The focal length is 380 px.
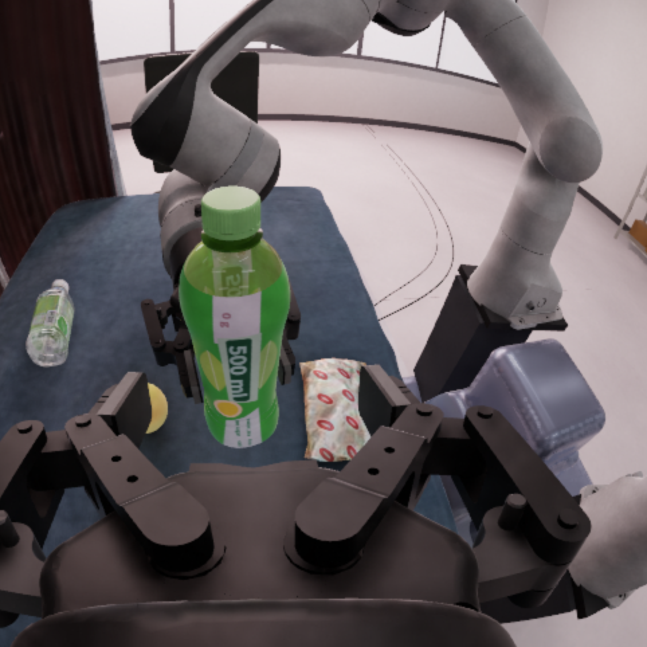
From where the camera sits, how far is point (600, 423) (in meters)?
0.50

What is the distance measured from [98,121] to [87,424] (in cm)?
95.0

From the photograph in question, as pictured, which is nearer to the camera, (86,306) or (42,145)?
(86,306)

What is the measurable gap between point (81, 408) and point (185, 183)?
32.8cm

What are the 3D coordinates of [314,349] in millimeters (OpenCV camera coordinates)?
(-13, 39, 555)

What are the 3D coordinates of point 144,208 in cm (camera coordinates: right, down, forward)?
(-42.4, -27.4, 79.2)

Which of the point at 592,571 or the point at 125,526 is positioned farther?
the point at 592,571

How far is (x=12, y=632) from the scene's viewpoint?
0.20 metres

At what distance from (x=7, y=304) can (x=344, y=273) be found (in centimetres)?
65.2

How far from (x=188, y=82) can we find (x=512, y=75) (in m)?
0.45

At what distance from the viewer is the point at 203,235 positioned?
0.599 feet

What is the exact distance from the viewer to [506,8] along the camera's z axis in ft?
1.17

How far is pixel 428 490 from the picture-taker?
41.7 cm

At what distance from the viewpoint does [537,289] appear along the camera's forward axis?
606 millimetres

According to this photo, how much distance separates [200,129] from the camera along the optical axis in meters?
0.32

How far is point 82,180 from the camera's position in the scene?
31.86 inches

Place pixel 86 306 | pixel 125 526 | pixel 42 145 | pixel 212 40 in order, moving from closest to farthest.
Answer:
pixel 125 526, pixel 212 40, pixel 86 306, pixel 42 145
